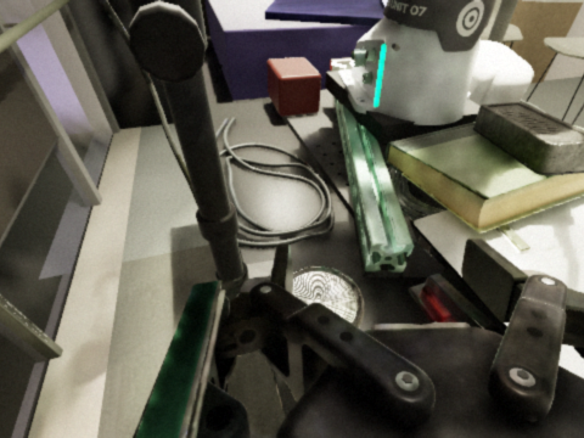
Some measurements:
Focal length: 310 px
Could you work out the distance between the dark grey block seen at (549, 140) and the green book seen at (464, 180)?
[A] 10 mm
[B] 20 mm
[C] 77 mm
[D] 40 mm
C
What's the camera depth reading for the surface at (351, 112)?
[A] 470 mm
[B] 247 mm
A
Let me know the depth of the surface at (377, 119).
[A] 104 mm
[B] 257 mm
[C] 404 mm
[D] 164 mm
C
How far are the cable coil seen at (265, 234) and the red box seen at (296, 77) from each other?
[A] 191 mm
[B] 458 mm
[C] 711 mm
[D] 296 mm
D
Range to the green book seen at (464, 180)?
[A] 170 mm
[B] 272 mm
B
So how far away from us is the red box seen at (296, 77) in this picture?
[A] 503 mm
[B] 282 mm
A
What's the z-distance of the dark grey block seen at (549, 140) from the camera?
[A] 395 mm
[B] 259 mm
B
